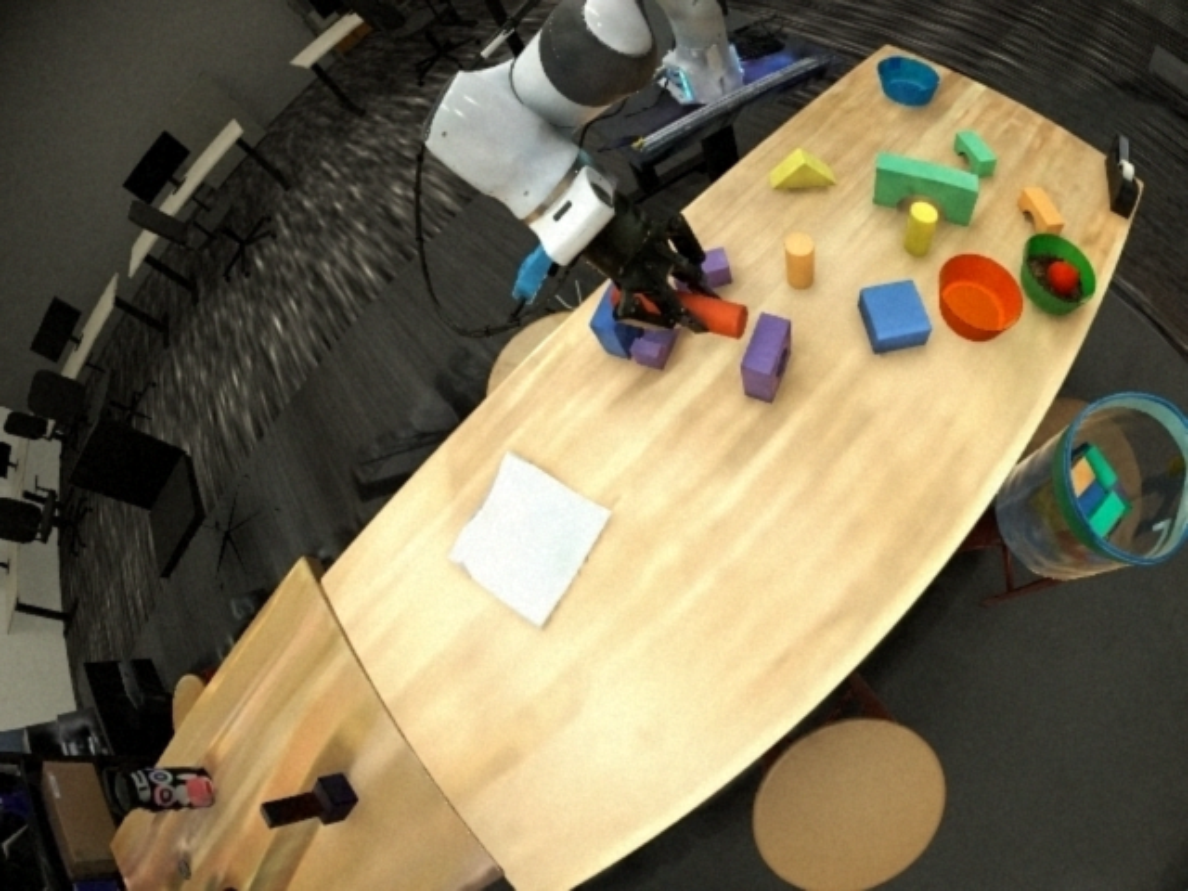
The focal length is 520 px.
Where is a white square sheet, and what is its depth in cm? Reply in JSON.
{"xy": [546, 520], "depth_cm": 65.4}
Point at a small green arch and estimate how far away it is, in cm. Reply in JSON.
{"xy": [969, 145], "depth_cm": 57.7}
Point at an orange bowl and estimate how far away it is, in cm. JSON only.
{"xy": [977, 297], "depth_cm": 54.6}
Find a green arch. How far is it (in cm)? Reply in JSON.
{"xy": [901, 182], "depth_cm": 58.1}
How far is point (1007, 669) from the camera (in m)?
1.098
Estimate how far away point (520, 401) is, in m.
0.733
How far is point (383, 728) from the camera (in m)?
0.632
